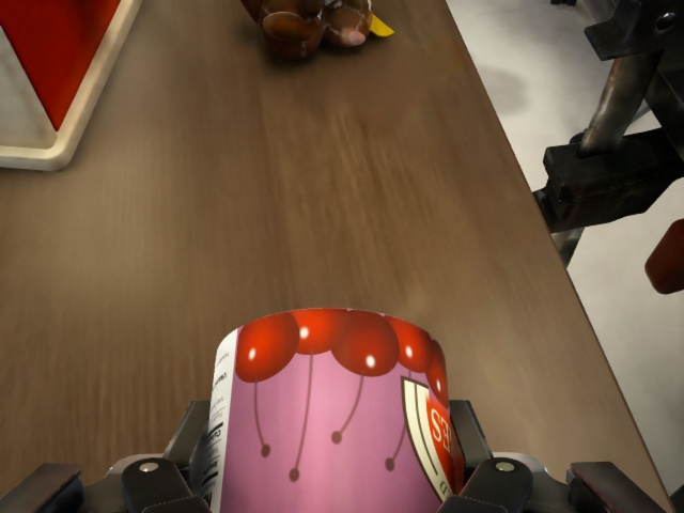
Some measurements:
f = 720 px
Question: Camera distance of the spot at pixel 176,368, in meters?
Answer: ~0.266 m

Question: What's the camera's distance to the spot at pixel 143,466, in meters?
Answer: ~0.153 m

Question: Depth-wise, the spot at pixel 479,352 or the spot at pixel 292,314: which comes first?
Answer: the spot at pixel 292,314

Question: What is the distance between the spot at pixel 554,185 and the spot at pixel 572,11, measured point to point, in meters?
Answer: ~1.313 m

